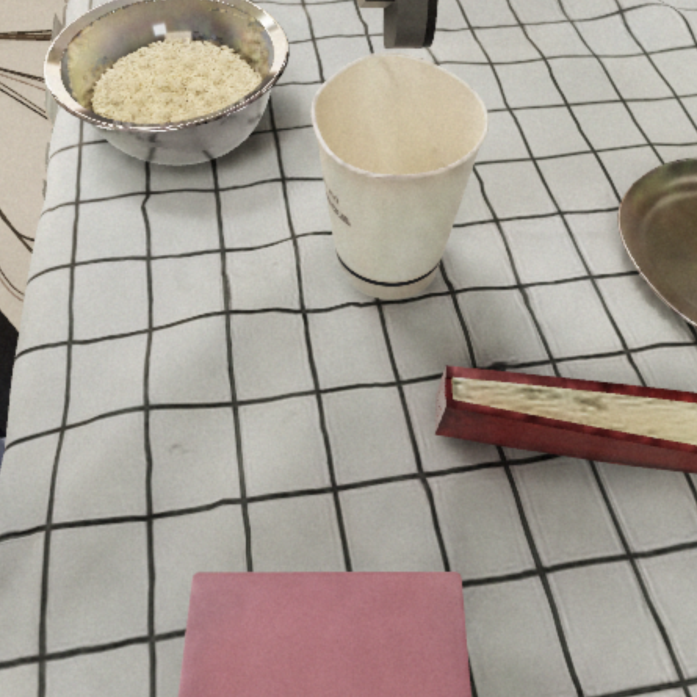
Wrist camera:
Judging from the image, how far is the white paper cup at (x=381, y=205) from the steel bowl at (x=262, y=49)? Report lengths in inches. A rough figure will do. Answer in JSON.
=> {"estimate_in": 7}
the white paper cup broader than 4 in
Answer in JSON.
=> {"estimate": false}
How far does the camera sit from the white paper cup? Report lengths in inches. A rough figure will do. Answer in JSON.
=> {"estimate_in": 9}
